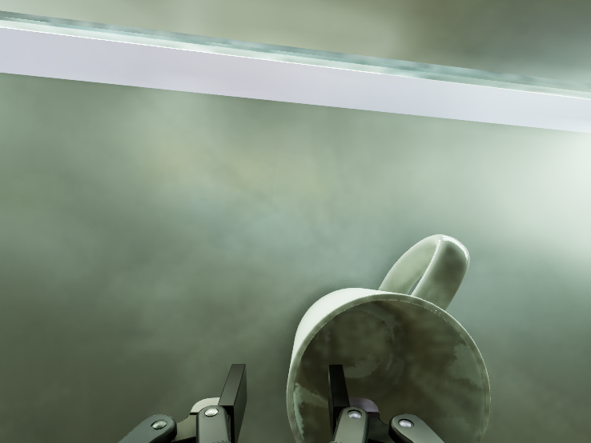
Need depth of point (x=248, y=185) from the camera. [centimeters] Number only.
26.7
Can you measure point (x=272, y=390) to point (x=127, y=99)? [centimeters] Number only.
23.3
please estimate depth for point (x=497, y=206)
[centimeters] Number only.
26.9
At what distance from the camera does point (x=296, y=321) appear? [centimeters] Number only.
25.8
Depth estimate for point (x=95, y=281), please. [centimeters] Number only.
25.8
